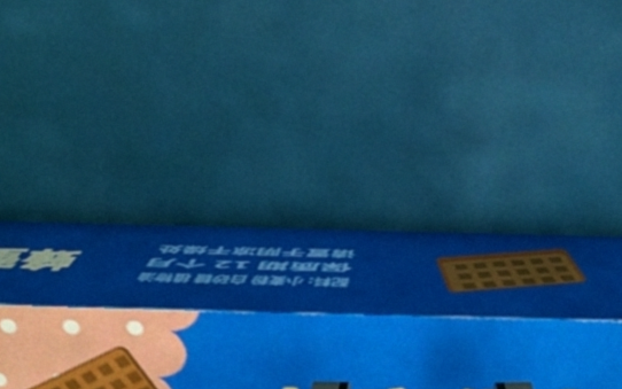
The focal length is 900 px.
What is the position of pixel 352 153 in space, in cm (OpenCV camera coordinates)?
(1.0, -1.0, 22.2)

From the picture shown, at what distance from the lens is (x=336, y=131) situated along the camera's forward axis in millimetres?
220

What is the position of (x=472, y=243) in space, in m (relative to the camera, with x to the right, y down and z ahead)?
(0.040, 0.012, 0.219)

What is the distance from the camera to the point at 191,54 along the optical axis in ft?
0.716

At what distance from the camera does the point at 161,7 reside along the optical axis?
215 millimetres

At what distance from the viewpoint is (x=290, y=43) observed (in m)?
0.213

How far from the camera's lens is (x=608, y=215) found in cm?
21.8

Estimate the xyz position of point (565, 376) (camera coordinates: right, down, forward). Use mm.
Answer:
(55, 40, 190)

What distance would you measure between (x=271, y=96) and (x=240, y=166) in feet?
0.067

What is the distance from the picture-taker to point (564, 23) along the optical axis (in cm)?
20.1

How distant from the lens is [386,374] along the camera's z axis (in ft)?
0.644

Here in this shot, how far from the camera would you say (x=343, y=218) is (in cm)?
22.9

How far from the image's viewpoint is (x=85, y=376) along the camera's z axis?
0.682ft
